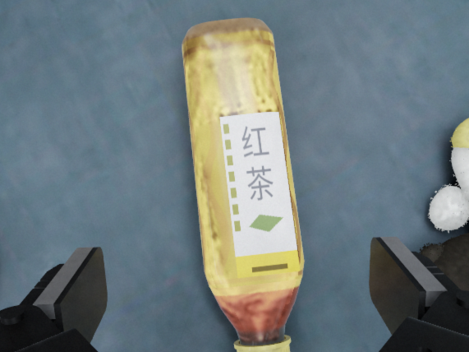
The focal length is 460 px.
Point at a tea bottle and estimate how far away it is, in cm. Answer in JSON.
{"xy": [237, 168], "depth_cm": 25.4}
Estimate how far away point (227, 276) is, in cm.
24.5
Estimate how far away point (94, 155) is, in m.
0.315
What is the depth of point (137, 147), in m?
0.316
